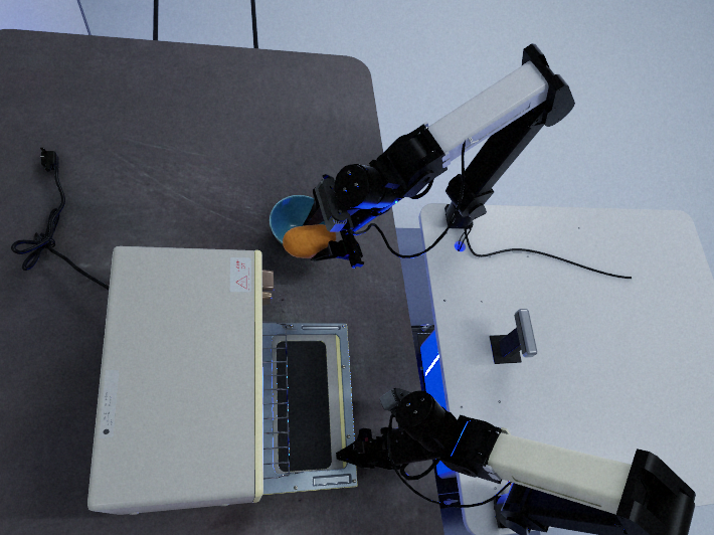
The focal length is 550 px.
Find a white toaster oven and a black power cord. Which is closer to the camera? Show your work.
White toaster oven: pixel (191, 349), depth ≈ 75.8 cm
Black power cord: pixel (48, 156), depth ≈ 99.9 cm
Depths: 75.8 < 99.9
Closer to the camera: white toaster oven
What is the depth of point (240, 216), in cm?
107.7
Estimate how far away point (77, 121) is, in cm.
106.9
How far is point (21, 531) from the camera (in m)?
0.803
